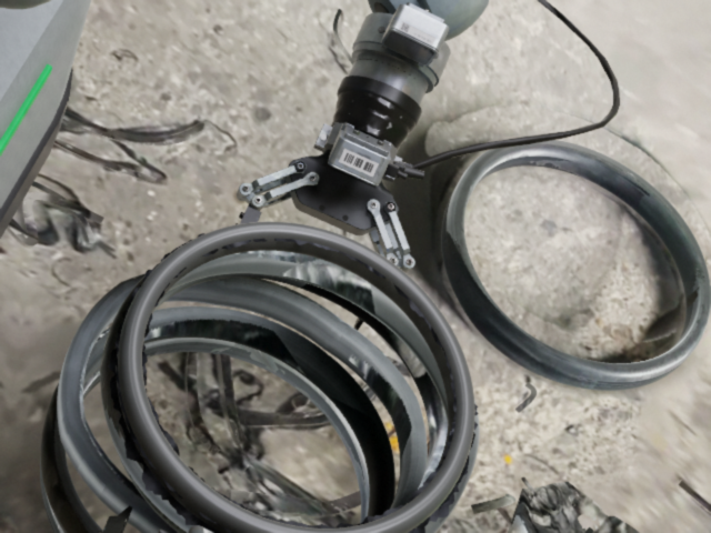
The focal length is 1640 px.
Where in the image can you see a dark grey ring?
(339,342)

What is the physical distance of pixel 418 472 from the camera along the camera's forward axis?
3.948ft

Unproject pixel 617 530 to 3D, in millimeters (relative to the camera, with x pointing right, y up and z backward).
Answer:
(215, -217, -1354)

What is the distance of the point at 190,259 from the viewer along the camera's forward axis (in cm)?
112.8

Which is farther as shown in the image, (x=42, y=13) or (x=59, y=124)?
(x=59, y=124)

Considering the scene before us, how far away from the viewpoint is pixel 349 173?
122.5 centimetres

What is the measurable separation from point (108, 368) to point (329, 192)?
0.879ft

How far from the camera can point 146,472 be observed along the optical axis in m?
1.049

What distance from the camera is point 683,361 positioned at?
1.464 m

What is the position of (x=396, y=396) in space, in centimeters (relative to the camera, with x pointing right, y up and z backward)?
(3.1, -9.9, -124.7)

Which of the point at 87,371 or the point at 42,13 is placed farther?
the point at 87,371

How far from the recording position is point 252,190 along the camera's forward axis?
1271mm

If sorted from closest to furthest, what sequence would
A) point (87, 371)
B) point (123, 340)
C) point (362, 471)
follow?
1. point (123, 340)
2. point (87, 371)
3. point (362, 471)

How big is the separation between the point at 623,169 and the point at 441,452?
489 millimetres

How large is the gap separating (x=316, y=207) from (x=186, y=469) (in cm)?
30.7

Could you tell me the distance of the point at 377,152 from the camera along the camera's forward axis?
1.225m

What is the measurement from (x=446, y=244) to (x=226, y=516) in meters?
0.489

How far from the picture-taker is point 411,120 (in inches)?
50.98
